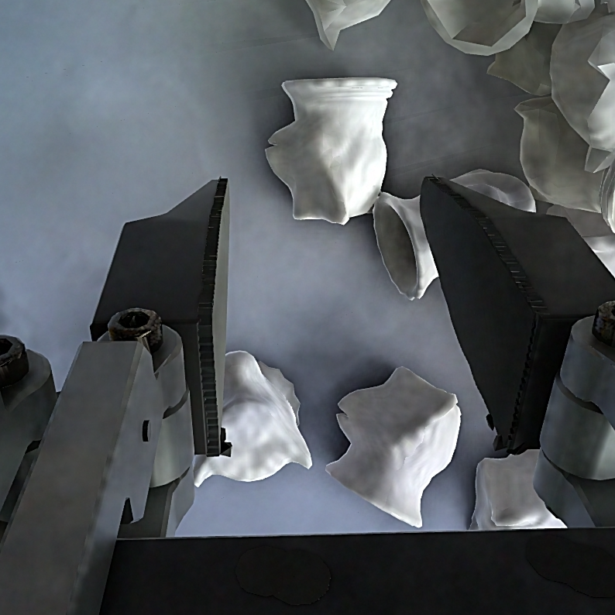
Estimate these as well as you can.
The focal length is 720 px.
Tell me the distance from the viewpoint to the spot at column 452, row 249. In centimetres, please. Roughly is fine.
12

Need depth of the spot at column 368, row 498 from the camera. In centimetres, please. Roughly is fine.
16

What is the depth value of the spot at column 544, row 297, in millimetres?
85

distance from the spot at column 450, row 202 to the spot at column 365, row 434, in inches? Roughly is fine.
3

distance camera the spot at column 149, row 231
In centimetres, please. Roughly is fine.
10

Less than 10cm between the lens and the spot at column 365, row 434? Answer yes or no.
no

